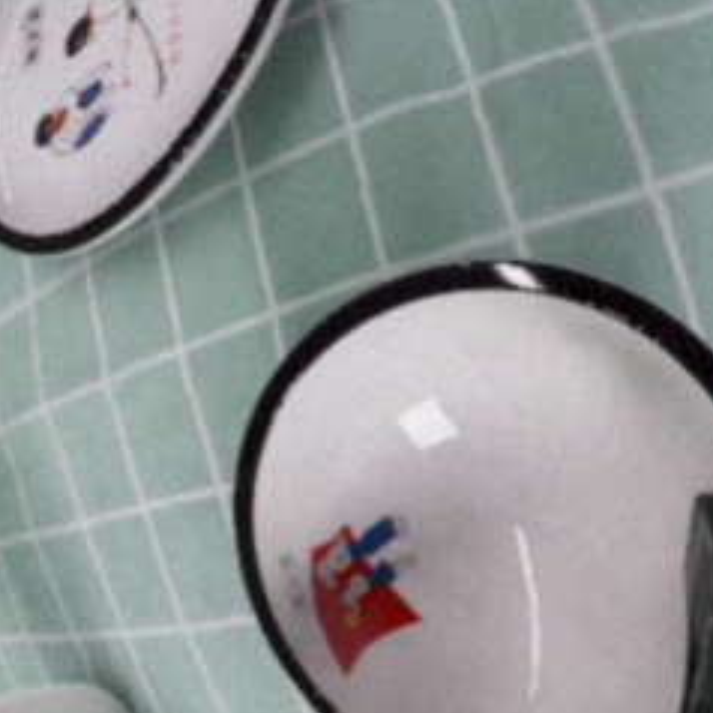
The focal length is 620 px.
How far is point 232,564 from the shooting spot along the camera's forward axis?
8.07 inches

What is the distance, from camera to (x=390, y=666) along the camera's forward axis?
140mm

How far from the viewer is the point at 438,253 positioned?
0.172m

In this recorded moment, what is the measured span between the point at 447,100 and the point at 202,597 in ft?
0.604

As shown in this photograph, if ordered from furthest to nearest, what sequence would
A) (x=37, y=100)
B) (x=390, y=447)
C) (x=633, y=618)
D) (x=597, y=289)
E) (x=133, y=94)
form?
(x=37, y=100) → (x=133, y=94) → (x=390, y=447) → (x=633, y=618) → (x=597, y=289)

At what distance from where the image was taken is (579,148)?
155 mm

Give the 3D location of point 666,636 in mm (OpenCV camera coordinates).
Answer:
(65, 62, 114)

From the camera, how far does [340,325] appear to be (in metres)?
0.118

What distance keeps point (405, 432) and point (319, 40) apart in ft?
0.423

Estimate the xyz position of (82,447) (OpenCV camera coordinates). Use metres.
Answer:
(-0.110, 0.034, 0.232)

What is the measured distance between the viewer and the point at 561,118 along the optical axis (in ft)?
0.515

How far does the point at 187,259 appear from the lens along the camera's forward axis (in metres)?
0.208

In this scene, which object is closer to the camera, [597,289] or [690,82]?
[597,289]

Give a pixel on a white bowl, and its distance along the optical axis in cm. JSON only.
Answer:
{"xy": [522, 417], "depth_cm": 14.2}

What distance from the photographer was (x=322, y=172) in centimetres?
18.6

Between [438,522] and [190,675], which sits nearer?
[438,522]

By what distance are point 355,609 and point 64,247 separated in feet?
0.498

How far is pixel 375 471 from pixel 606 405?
58 millimetres

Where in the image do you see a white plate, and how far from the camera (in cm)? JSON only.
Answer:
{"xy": [49, 67], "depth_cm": 23.2}
